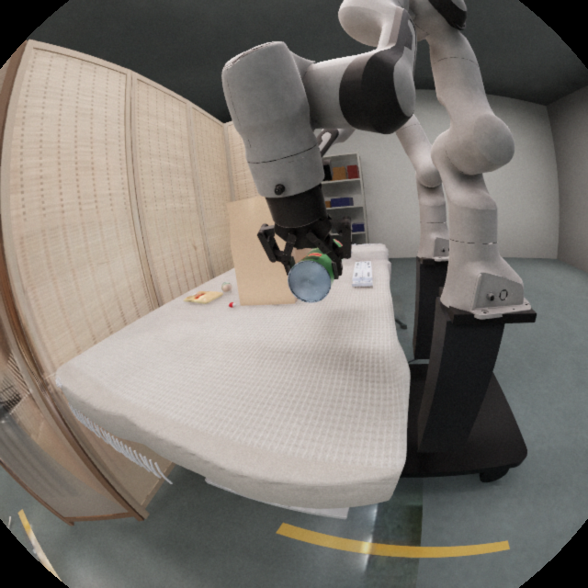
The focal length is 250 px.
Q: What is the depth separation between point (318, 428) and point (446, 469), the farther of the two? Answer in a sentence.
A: Seen from the camera, point (446, 469) lies further off than point (318, 428) by about 13.3 inches.
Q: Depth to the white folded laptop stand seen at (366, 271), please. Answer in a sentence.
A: From the look of it, the white folded laptop stand seen at (366, 271) is 31.8 inches from the camera.
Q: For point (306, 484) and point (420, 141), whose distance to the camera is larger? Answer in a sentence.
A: From the camera's viewpoint, the farther of point (306, 484) and point (420, 141) is point (420, 141).
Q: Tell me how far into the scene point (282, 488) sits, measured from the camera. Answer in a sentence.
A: From the look of it, point (282, 488) is 8.2 inches from the camera.
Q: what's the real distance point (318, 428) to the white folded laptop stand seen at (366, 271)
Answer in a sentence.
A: A straight line from point (318, 428) to the white folded laptop stand seen at (366, 271) would be 24.6 inches long.
